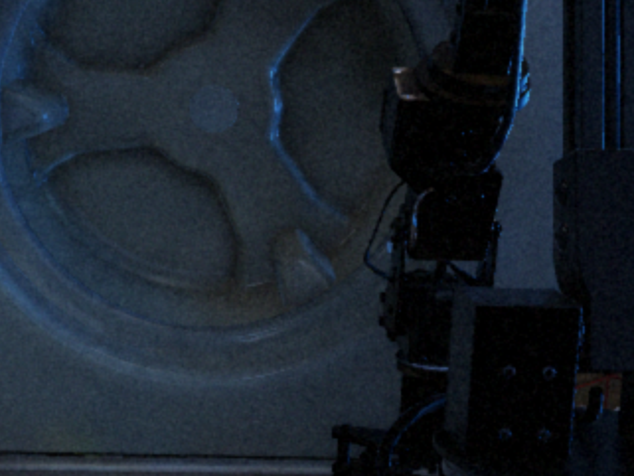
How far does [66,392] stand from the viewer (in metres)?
0.777

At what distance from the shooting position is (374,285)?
812mm

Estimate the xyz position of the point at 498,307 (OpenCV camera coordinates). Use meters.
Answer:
(0.054, 0.021, 0.451)

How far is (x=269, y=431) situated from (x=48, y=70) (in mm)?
247

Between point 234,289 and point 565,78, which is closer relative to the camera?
point 565,78

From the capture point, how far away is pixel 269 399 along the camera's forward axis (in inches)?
31.05

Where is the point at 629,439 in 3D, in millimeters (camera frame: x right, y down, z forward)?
(98, 64, 483)

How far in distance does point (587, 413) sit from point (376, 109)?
43.1 centimetres

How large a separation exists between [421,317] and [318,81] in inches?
9.42

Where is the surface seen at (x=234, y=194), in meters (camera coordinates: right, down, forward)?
(-0.049, -0.026, 0.882)

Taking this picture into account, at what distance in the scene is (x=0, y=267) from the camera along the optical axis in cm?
77.1

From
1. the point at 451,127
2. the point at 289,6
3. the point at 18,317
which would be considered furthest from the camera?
the point at 289,6

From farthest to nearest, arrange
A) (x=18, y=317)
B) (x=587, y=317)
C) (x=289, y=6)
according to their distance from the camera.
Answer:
1. (x=289, y=6)
2. (x=18, y=317)
3. (x=587, y=317)

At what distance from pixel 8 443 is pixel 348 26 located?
31.3 cm

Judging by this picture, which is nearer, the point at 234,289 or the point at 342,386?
the point at 342,386

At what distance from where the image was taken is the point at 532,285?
79.2 centimetres

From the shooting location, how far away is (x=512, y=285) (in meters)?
0.791

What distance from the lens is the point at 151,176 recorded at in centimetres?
89.2

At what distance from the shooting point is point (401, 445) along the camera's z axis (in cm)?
71.4

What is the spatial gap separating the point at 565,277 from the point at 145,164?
17.89 inches

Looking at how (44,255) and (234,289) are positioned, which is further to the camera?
(234,289)

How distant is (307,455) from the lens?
79.6 centimetres

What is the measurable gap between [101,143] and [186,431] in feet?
0.611
